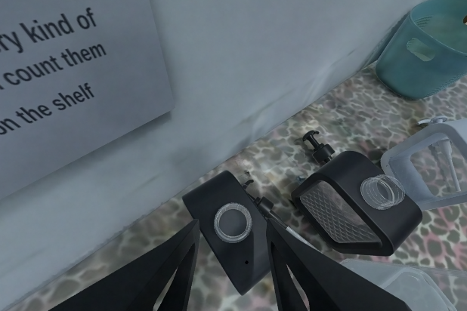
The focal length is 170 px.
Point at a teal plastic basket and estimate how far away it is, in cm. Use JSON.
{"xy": [419, 69], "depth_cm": 31.6}
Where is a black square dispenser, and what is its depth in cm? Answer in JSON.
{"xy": [245, 243], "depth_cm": 13.6}
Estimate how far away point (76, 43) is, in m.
0.075
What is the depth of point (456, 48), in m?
0.388
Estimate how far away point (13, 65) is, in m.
0.068
